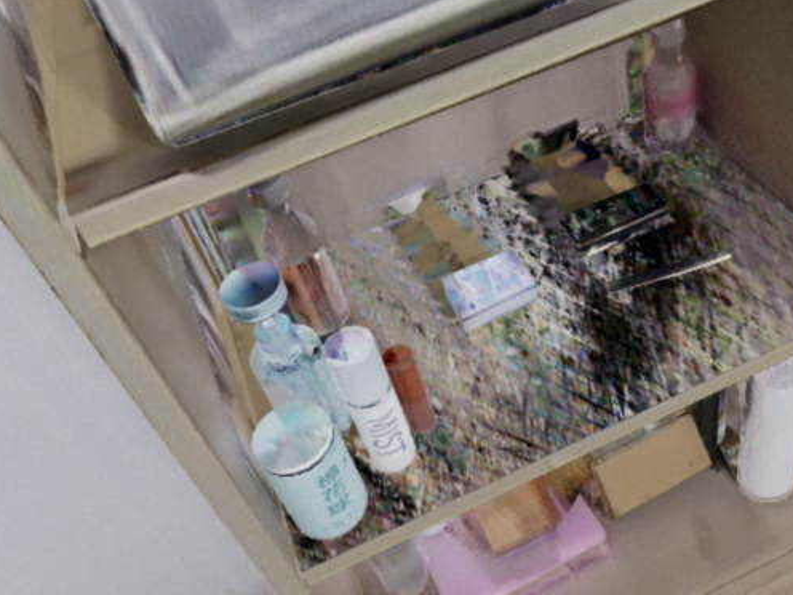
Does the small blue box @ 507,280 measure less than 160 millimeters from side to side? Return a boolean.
true
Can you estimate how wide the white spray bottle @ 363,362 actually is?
30 millimeters
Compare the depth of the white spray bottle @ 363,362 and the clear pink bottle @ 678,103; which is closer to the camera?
the white spray bottle
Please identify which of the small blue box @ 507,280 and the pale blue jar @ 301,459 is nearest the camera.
the pale blue jar
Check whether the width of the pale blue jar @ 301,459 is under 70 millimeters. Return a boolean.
true
